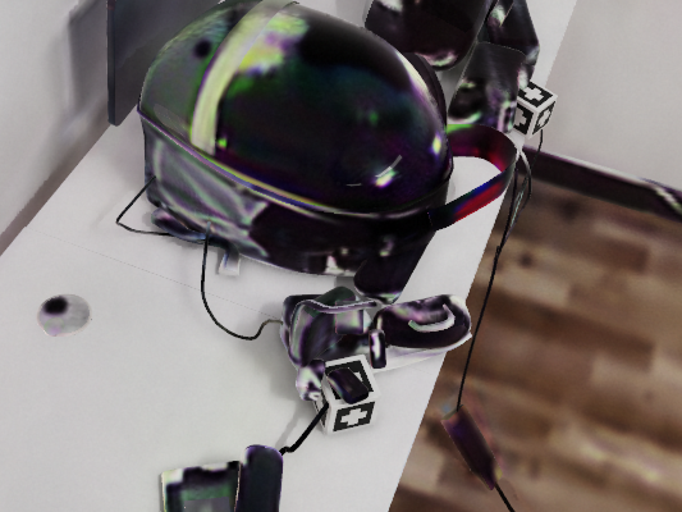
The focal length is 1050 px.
Q: how far away is the surface at 248,394 from the camera in this shot
Tell me briefly.
A: The depth at the surface at 248,394 is 133 cm.
Q: how far away is the surface at 555,362 from the camera in this shot
Tell me briefly.
A: The depth at the surface at 555,362 is 239 cm.
Q: how far away is the glossy black dome seen at 280,142 from the camera in this shot
Answer in a sentence.
A: The depth at the glossy black dome seen at 280,142 is 135 cm.
Q: how far away is the surface at 499,99 from the camera in this shot
Tell me briefly.
A: The depth at the surface at 499,99 is 168 cm.
Q: how far away is the surface at 95,391 from the camera in this shot
Tell me briefly.
A: The depth at the surface at 95,391 is 131 cm.
